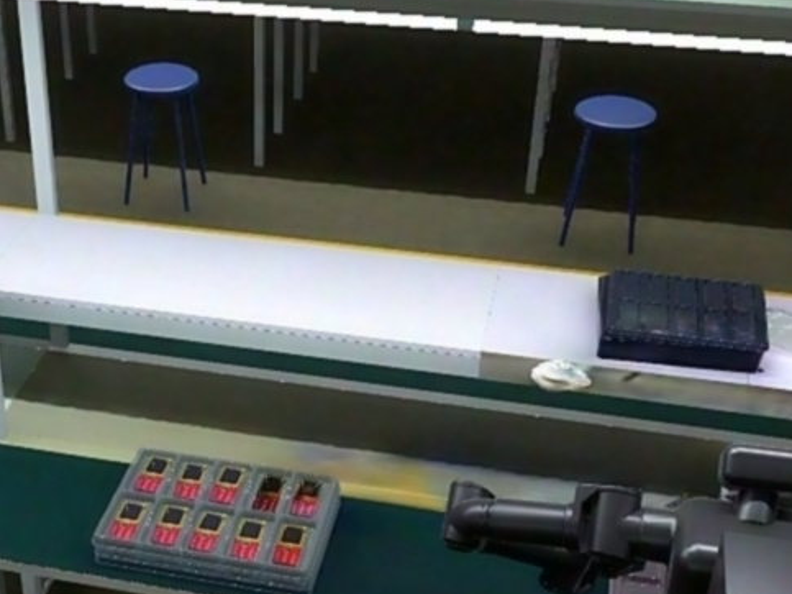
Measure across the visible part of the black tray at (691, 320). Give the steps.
True size ≈ 33.4 cm
Edges: (606, 301), (767, 318)
Size in pixels = √((767 - 606)² + (318 - 301)²) = 162 px
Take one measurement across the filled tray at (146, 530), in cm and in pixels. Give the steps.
True size ≈ 49.6 cm
Edges: (115, 493), (326, 529)
Size in pixels = √((326 - 115)² + (529 - 493)²) = 214 px
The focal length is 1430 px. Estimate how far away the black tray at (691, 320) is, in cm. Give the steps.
Distance = focal length × true size / size in pixels = 1430 × 33.4 / 162 = 294.8 cm
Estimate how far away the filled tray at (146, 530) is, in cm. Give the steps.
Distance = focal length × true size / size in pixels = 1430 × 49.6 / 214 = 331.4 cm
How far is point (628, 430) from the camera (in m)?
3.582
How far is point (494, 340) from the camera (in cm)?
317.2
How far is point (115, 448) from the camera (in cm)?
356.4
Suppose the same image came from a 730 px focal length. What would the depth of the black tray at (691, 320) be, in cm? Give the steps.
Distance = focal length × true size / size in pixels = 730 × 33.4 / 162 = 150.5 cm
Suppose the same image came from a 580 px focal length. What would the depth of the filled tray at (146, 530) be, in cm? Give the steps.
Distance = focal length × true size / size in pixels = 580 × 49.6 / 214 = 134.4 cm
